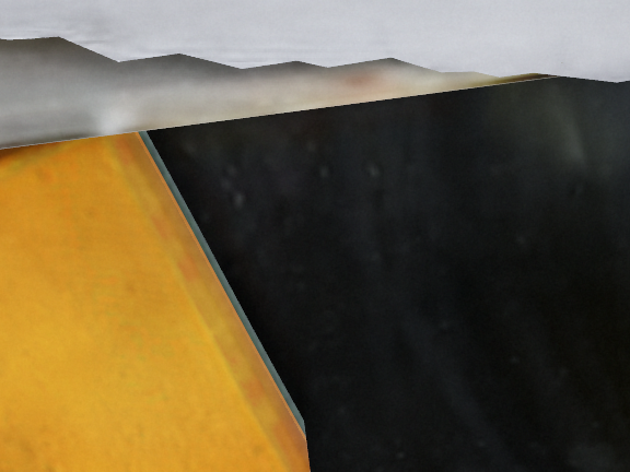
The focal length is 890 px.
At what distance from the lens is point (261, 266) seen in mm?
212

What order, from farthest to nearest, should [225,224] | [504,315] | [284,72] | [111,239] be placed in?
[504,315] → [225,224] → [111,239] → [284,72]

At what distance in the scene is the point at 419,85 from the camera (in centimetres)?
14.4

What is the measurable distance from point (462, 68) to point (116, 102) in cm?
5.6

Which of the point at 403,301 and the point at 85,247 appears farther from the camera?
the point at 403,301

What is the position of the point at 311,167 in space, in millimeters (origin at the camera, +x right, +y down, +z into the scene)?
(-1, -16, 202)

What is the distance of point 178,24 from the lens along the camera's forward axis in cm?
13.9

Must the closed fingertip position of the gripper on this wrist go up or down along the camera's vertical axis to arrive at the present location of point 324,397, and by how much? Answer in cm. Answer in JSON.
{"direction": "down", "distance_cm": 3.1}

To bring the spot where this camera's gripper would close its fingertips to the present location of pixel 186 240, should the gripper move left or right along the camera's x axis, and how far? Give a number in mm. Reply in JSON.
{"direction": "left", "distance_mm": 28}

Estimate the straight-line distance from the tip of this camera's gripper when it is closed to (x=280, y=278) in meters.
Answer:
0.112

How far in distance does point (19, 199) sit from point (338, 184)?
7.1 centimetres

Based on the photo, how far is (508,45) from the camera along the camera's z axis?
0.467 ft

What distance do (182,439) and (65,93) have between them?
3.69 inches

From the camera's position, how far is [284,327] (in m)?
0.221

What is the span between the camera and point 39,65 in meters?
0.151

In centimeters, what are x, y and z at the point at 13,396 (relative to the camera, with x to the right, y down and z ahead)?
(-6.6, 3.5, 19.4)

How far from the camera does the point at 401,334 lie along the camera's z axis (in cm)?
22.5

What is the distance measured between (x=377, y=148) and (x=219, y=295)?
4.9 centimetres

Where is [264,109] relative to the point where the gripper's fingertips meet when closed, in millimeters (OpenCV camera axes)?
(-9, -31, 41)

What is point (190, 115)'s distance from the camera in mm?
142

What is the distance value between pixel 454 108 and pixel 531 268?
4.8 centimetres

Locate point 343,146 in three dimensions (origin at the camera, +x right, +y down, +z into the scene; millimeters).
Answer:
(7, -20, 200)

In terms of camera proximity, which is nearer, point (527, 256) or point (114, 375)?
point (114, 375)

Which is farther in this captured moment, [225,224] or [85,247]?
[225,224]

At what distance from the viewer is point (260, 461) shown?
0.689 ft

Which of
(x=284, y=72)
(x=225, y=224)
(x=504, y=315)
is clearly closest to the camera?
(x=284, y=72)

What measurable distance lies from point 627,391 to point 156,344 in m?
0.130
